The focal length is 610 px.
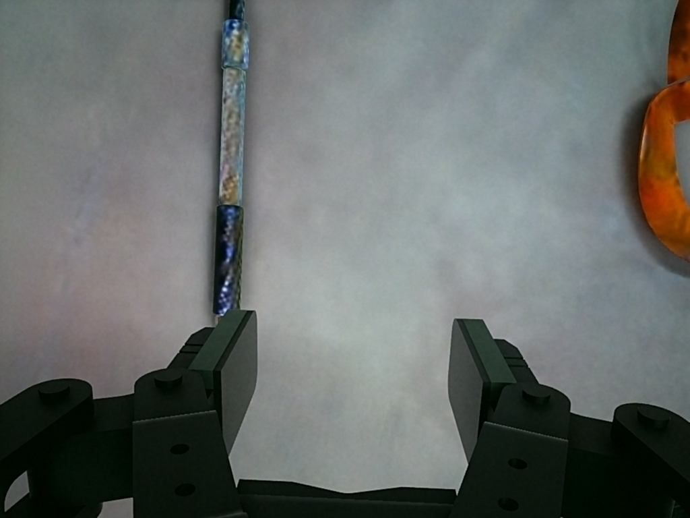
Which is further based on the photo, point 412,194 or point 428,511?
point 412,194

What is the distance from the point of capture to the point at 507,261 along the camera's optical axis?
0.240 metres

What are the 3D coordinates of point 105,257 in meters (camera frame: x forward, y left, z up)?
(0.242, 0.095, 0.000)

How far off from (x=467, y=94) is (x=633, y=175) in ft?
0.239

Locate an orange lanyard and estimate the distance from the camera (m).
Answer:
(656, 197), 0.232 m

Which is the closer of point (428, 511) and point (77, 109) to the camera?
point (428, 511)

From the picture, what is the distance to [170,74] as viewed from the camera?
243 mm

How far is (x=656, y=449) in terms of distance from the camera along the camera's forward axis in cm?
9.5

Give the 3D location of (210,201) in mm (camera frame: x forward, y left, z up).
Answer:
(242, 53, 23)

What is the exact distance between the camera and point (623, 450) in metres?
0.101

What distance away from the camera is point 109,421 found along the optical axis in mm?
107

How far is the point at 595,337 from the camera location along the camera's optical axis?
0.239 m

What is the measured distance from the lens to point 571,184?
240mm

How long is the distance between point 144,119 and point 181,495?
0.196 meters

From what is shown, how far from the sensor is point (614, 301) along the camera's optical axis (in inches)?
9.40

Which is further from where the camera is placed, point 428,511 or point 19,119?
point 19,119

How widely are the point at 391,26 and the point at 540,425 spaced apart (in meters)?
0.185

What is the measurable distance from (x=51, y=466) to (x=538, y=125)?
20.6cm
